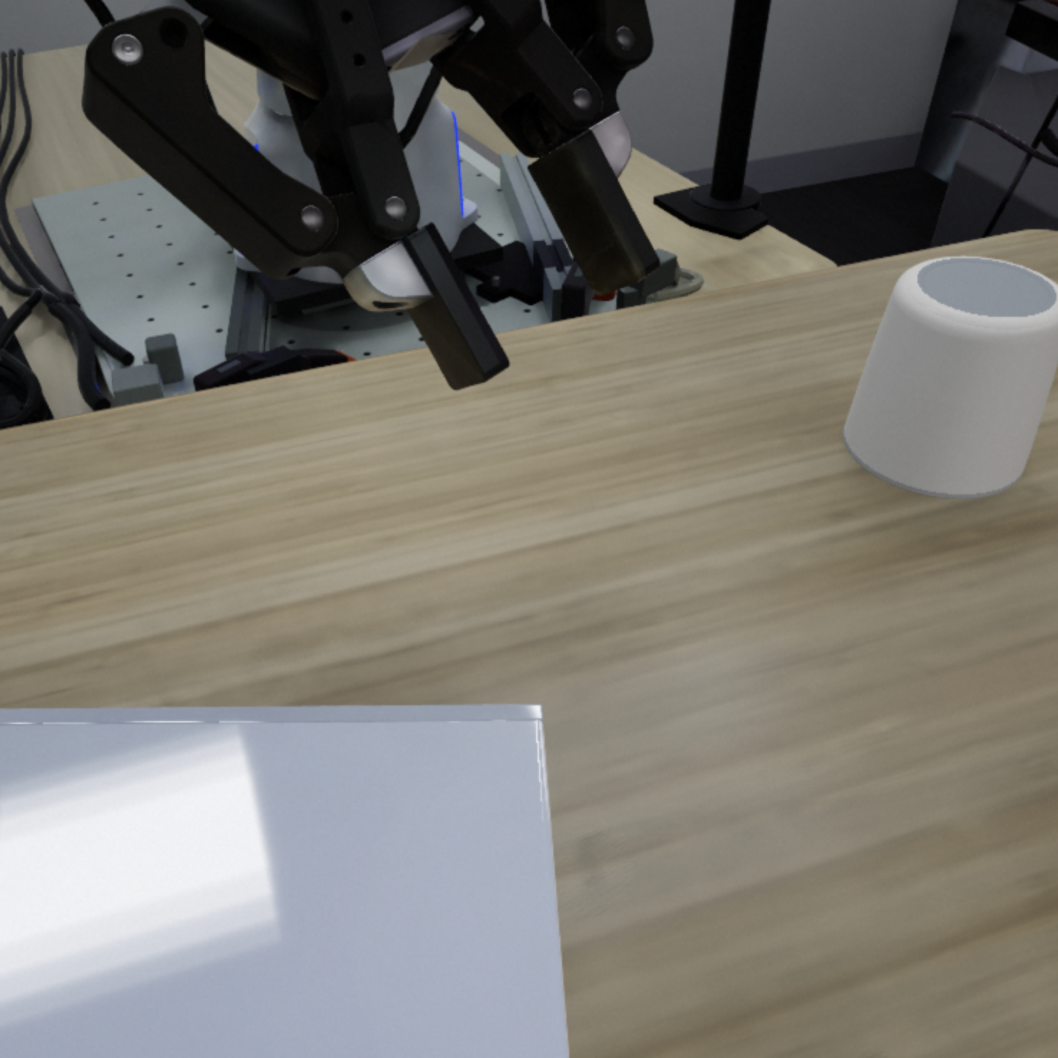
### Need to know how long the white cup at pixel (991,372) is before moving on. Give it in inches.
It's about 3.9 inches long.

